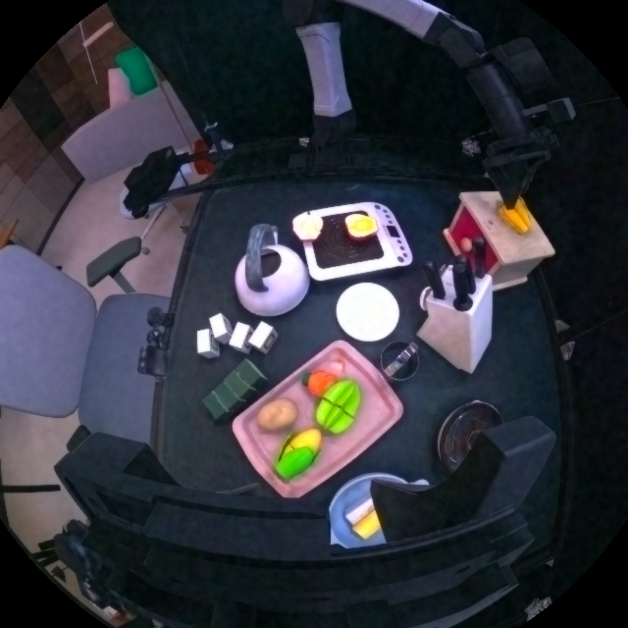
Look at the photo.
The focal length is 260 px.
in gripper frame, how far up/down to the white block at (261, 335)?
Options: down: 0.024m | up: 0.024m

up: 0.024m

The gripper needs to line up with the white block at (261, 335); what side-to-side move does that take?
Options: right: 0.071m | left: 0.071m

left: 0.071m

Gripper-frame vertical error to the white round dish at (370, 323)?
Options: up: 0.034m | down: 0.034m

up: 0.034m

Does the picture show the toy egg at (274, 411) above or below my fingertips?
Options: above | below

above

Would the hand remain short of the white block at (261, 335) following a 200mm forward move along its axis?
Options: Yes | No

Yes

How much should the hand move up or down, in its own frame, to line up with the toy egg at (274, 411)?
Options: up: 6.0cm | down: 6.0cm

down: 6.0cm

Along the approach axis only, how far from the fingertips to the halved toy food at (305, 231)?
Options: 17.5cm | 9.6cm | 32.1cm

32.1cm

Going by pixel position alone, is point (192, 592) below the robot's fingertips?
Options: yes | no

yes

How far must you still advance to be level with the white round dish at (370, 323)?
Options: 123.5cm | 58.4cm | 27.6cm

27.6cm

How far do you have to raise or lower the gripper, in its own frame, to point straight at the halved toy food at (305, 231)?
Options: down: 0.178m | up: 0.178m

up: 0.178m

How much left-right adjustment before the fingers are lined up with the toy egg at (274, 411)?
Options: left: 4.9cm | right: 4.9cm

left: 4.9cm

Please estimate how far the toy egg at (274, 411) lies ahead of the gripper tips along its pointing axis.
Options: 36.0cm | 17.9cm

17.9cm

